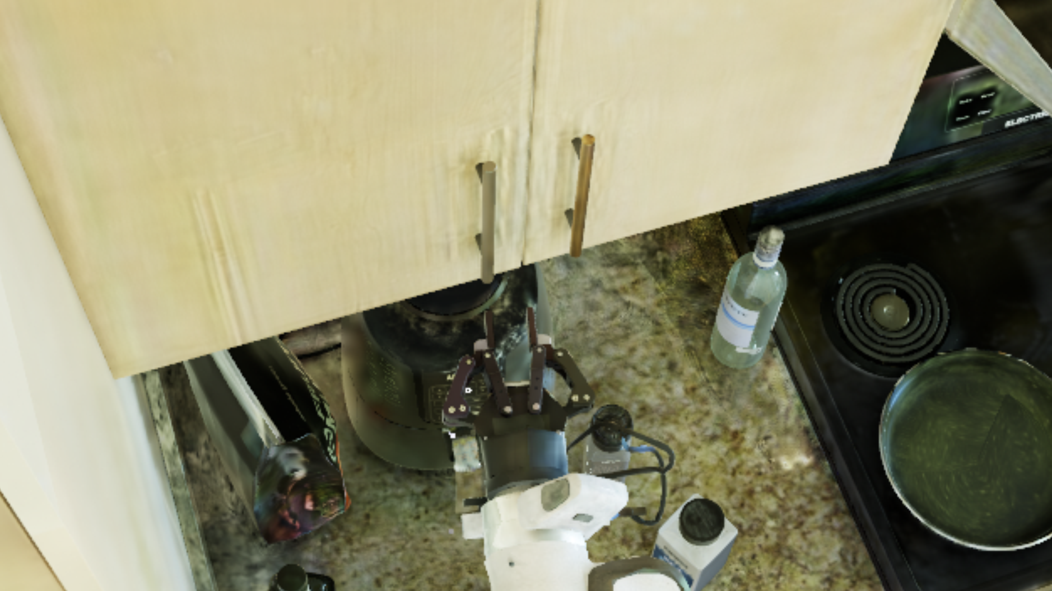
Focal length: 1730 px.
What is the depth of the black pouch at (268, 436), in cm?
206.4
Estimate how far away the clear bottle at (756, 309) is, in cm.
220.7
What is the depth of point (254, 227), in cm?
148.4
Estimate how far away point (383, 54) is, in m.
1.331
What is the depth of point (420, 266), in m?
1.649
